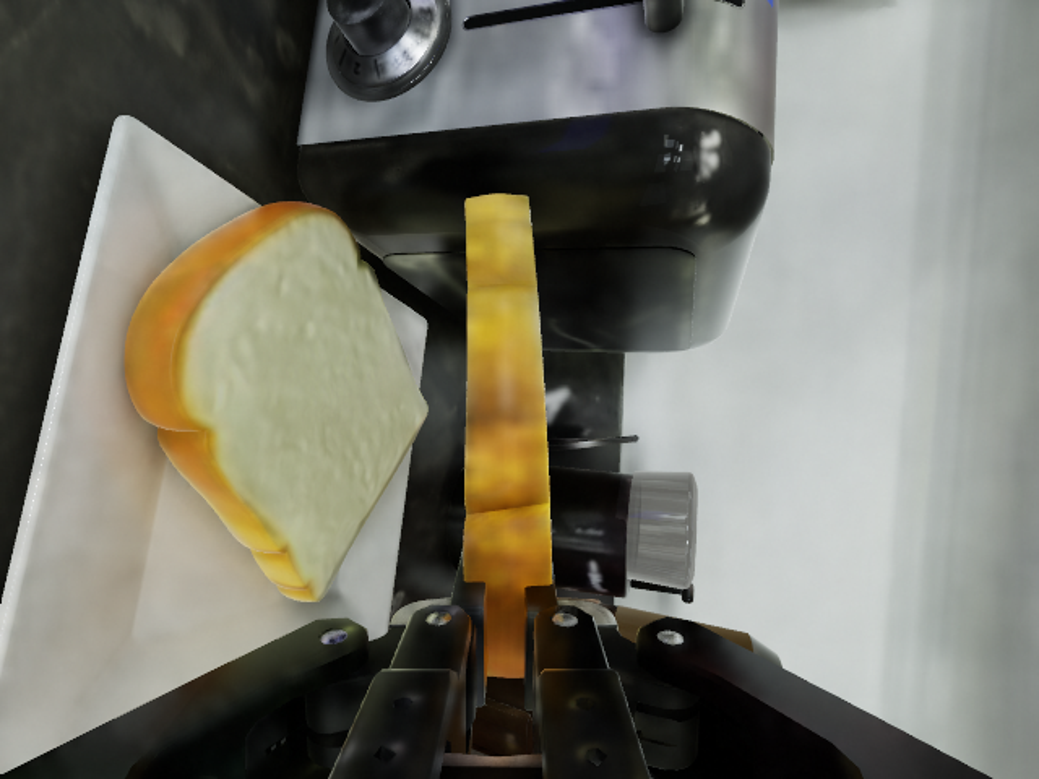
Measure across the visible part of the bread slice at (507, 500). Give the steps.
Actual size ≈ 13.5 cm
Edge pixels: (507, 194), (507, 677)
Apparent size = 677 - 194 = 483 px
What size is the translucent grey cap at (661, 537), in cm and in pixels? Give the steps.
Actual size ≈ 8.0 cm
Edge pixels: (659, 592), (664, 472)
Apparent size = √((664 - 659)² + (592 - 472)²) = 120 px
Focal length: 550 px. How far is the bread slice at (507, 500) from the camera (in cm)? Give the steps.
Distance = focal length · actual size / apparent size = 550 · 13.5 / 483 = 15.4 cm
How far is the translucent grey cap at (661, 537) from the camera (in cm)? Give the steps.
Distance = focal length · actual size / apparent size = 550 · 8.0 / 120 = 36.7 cm
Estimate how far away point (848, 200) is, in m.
0.48
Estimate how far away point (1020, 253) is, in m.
0.45
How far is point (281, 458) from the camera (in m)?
0.19
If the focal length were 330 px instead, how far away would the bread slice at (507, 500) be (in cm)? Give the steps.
Distance = focal length · actual size / apparent size = 330 · 13.5 / 483 = 9.2 cm
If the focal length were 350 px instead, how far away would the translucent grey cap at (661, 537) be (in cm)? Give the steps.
Distance = focal length · actual size / apparent size = 350 · 8.0 / 120 = 23.3 cm
